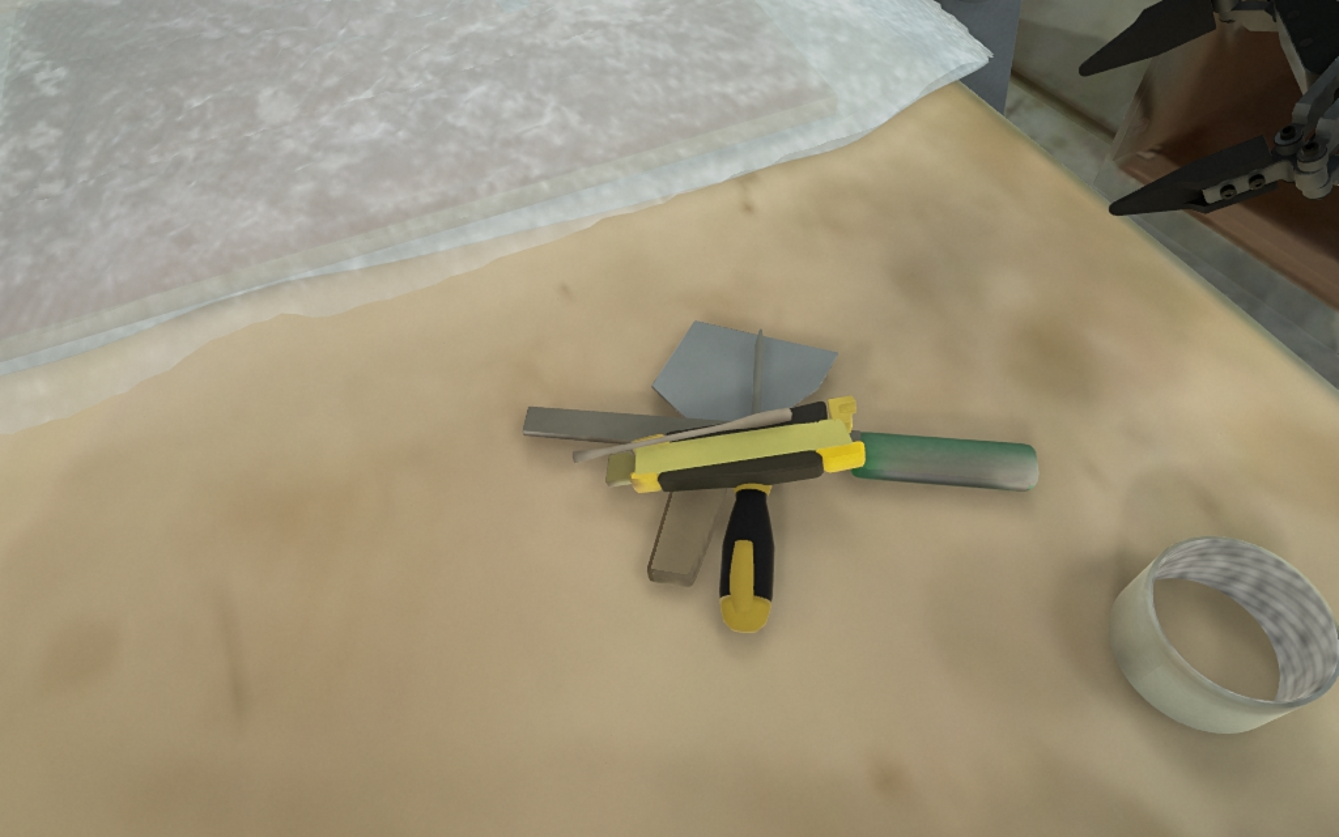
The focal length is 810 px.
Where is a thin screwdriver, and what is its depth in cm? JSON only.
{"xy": [749, 420], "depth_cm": 43.6}
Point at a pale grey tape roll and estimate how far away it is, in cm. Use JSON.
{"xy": [1303, 623], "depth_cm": 38.1}
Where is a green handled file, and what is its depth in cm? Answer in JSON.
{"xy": [1023, 476], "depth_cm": 44.1}
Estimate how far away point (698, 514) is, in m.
0.445
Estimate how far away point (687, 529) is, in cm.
44.0
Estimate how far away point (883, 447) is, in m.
0.455
